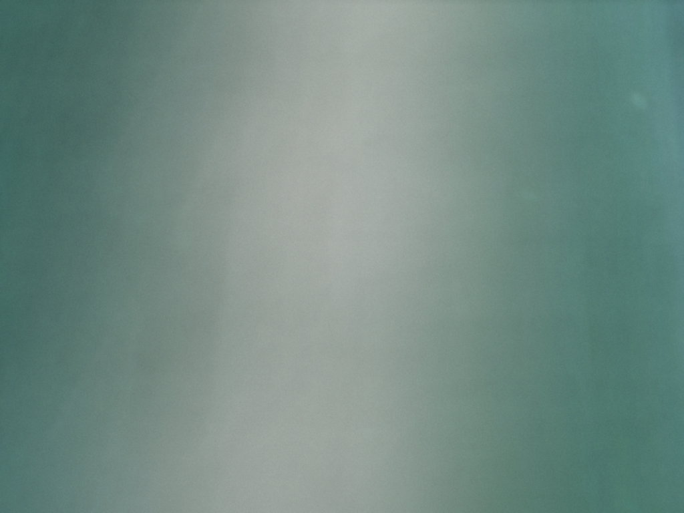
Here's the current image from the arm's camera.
[request] Estimate how far from the lens the point at (349, 495) is. Give it in millimeters. Return JSON.
[reply] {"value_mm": 127}
[request] I'd like the distance from the camera to the point at (485, 193). Give it in millimeters. Return JSON.
[reply] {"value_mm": 147}
[request] Looking at this photo, would you say the point at (53, 53) is nearer to the camera than the point at (551, 302)? Return JSON.
[reply] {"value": false}
[request] The point at (349, 495) to the point at (551, 302), how far? Give it in millimeters. Return JSON.
[reply] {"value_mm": 53}
[request] Looking at this photo, what's the depth of the point at (365, 376)? Give it in millimeters. Return JSON.
[reply] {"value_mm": 135}
[request] Check whether the distance from the camera to the point at (503, 462) is below 300 mm. Return JSON.
[reply] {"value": true}
[request] Give the depth of the point at (367, 450) relative to the camera. Give it in millimeters. Return JSON.
[reply] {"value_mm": 130}
